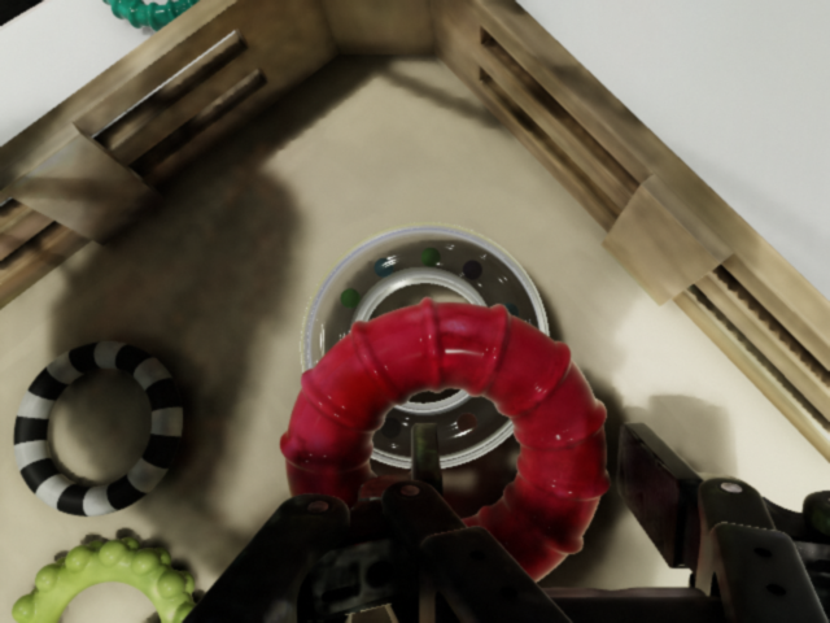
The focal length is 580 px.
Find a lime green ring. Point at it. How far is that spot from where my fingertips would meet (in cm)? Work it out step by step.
Where the fingertips would meet: at (522, 449), depth ≈ 17.0 cm
Lime green ring: at (92, 565), depth ≈ 19.1 cm
Forward = object depth − fingertip depth = 19.1 − 17.0 = 2.1 cm
Right of the fingertips ≈ -13.8 cm
Down from the fingertips ≈ 4.3 cm
Distance = √(forward² + right² + down²) = √(2.1² + (-13.8)² + 4.3²) = 14.6 cm
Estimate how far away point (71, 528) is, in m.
0.204
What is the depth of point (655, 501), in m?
0.141
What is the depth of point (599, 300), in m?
0.205
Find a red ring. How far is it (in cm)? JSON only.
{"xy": [343, 444], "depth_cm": 15.7}
